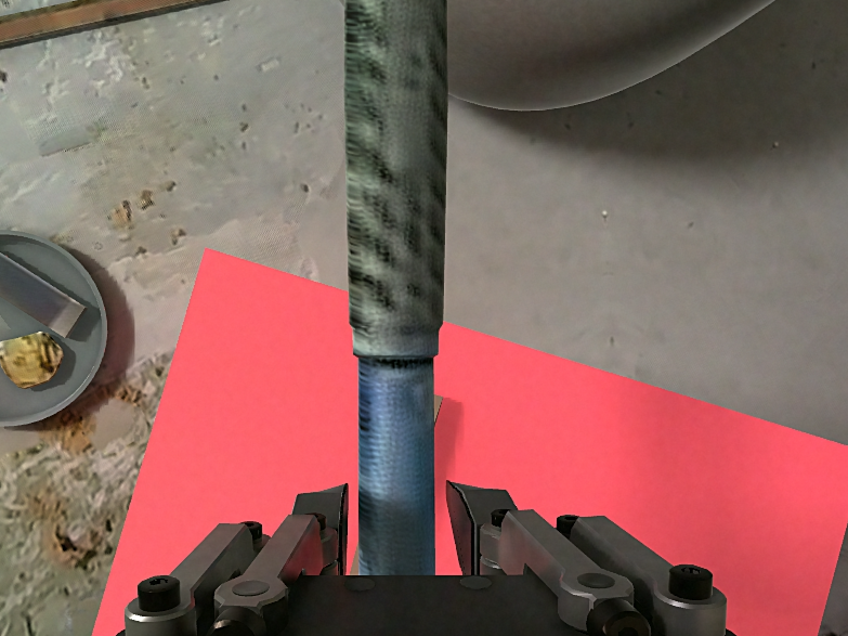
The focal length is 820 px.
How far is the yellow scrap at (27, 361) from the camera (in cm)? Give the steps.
Physical size ≈ 5.5 cm
Opposite edges: (2, 368), (62, 352)
Size in pixels = √((62 - 2)² + (368 - 352)²) = 62 px
Depth = focal length × physical size / size in pixels = 820 × 5.5 / 62 = 72.7 cm
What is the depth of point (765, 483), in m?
0.36
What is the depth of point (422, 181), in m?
0.21
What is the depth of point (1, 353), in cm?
74.4
